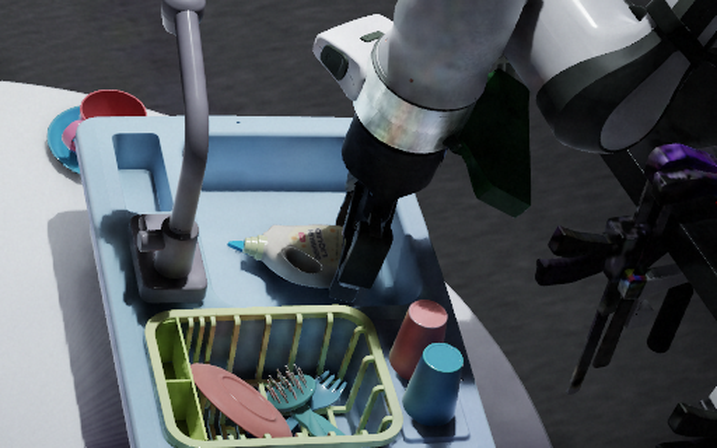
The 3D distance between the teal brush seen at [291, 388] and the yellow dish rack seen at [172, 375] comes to 0.09 metres.
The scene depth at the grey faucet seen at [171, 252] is 1.86 metres.
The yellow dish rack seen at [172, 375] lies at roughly 1.88 metres from the camera.
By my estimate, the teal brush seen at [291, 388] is 1.88 metres from the camera.
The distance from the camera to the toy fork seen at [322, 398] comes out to 1.91 metres.
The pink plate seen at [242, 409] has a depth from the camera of 1.81 metres.
